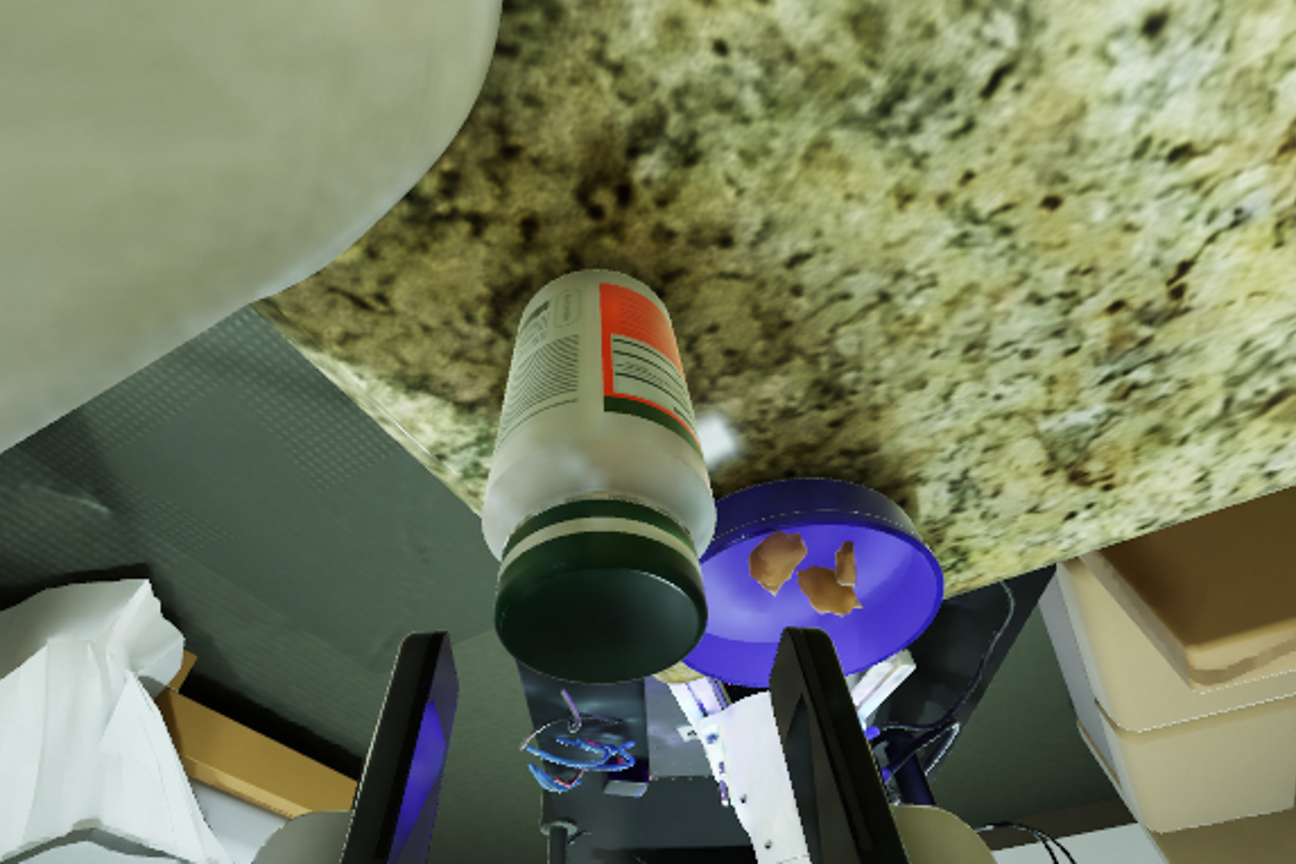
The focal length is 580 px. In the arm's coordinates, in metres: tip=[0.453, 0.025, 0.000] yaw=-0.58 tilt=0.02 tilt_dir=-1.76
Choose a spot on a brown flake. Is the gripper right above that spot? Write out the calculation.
Brown flake: pixel (767, 568)
Spot straight below the gripper: (603, 358)
Offset right in the picture: about 0.065 m
Offset up in the picture: about -0.089 m
Picture right, in the arm's axes = (cos(yaw), sin(yaw)) = (cos(-0.58), sin(-0.58)) = (0.836, -0.548)
Picture up, in the arm's axes = (-sin(yaw), cos(yaw)) = (0.548, 0.836)
Move = offset right * picture right + offset up * picture up = 0.065 * (0.836, -0.548) + (-0.089) * (0.548, 0.836) = (0.006, -0.110) m
Target = tip + move = (0.453, 0.025) + (0.006, -0.110) = (0.459, -0.085) m
Distance to move = sqrt(0.006^2 + (-0.110)^2) = 0.110 m
Lined up (within 0.02 m)? 0.110 >= 0.02, so no
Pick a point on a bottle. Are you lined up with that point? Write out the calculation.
Bottle: pixel (607, 419)
Spot straight below the gripper: (603, 358)
Offset right in the picture: about -0.001 m
Offset up in the picture: about 0.031 m (measured in the arm's xy plane; from this camera angle, the point appears below the landing spot)
Picture right, in the arm's axes = (cos(yaw), sin(yaw)) = (cos(-0.58), sin(-0.58)) = (0.836, -0.548)
Picture up, in the arm's axes = (-sin(yaw), cos(yaw)) = (0.548, 0.836)
Move = offset right * picture right + offset up * picture up = -0.001 * (0.836, -0.548) + 0.031 * (0.548, 0.836) = (0.016, 0.026) m
Target = tip + move = (0.453, 0.025) + (0.016, 0.026) = (0.469, 0.051) m
Distance to move = sqrt(0.016^2 + 0.026^2) = 0.031 m
Lined up (within 0.02 m)? 0.031 >= 0.02, so no
